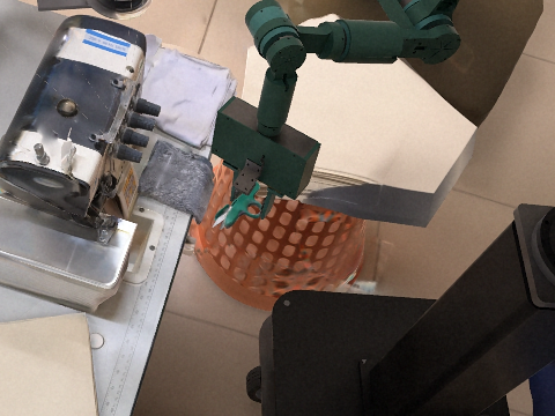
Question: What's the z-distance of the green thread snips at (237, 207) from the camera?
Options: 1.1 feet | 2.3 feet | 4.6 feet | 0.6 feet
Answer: 4.6 feet

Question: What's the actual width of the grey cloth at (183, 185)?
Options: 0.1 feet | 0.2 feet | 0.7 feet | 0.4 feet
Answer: 0.4 feet

